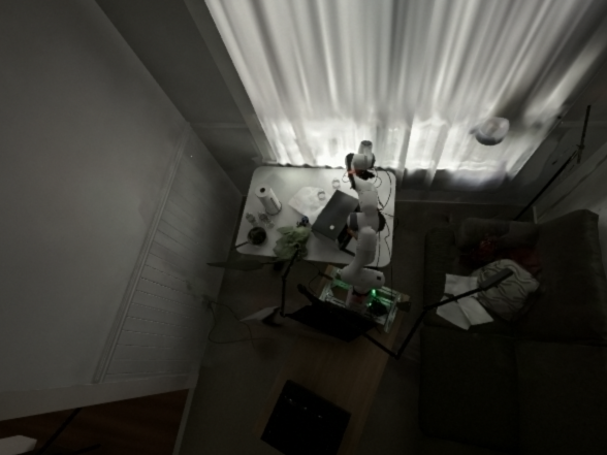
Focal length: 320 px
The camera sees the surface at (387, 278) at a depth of 9.7 ft.
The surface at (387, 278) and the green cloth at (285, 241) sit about 3.7 ft from each other.
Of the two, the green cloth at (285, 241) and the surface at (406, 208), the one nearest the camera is the green cloth at (285, 241).
